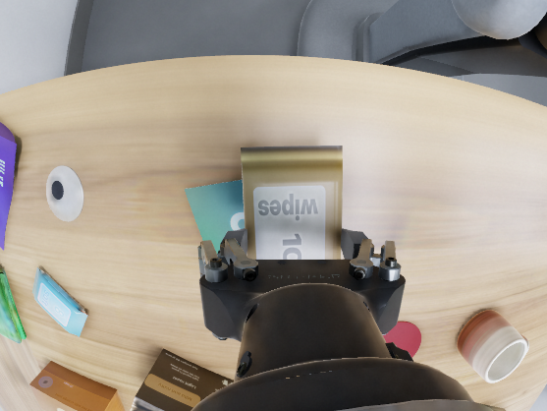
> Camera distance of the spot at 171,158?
10.7 inches.
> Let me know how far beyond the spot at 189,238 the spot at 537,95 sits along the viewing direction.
24.6 inches.
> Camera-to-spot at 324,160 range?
8.1 inches.
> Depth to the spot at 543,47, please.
6.7 inches.
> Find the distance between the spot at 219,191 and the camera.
10.8 inches.
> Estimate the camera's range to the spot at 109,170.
10.9 inches.
